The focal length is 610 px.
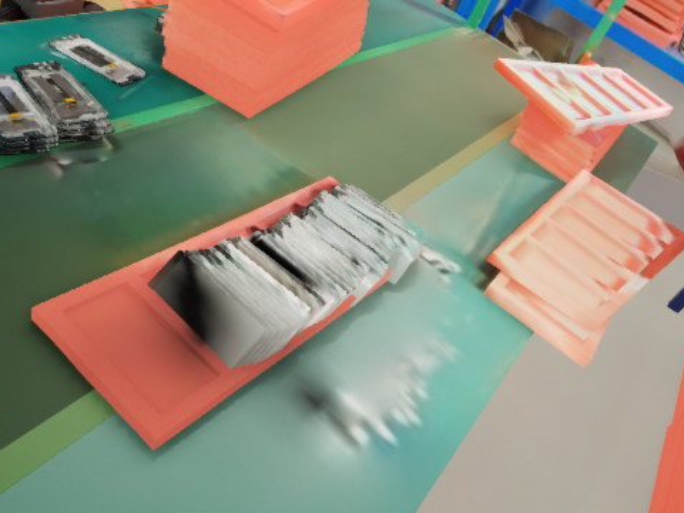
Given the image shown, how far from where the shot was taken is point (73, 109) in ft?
3.11

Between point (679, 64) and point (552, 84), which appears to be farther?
point (679, 64)

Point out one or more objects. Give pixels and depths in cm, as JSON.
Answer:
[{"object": "screen assembly", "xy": [103, 64], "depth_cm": 112.3}]

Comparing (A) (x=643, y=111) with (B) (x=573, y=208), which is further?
(A) (x=643, y=111)

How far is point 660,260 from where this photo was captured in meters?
1.22

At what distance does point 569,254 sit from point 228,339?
0.70 meters

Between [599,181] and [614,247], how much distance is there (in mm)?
238

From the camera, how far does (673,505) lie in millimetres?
1677

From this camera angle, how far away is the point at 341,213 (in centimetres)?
96.4

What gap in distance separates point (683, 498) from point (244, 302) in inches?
60.54

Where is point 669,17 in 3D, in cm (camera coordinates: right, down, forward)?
(124.0, -90.6, 224.8)

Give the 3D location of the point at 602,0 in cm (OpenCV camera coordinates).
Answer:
(102.3, -100.7, 234.6)

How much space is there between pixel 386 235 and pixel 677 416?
5.515ft

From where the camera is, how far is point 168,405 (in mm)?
678

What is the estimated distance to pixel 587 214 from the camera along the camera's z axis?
1.28m

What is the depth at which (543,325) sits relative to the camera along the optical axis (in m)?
0.98

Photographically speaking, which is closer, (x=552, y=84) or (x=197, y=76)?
(x=197, y=76)

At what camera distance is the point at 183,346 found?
73.7 cm
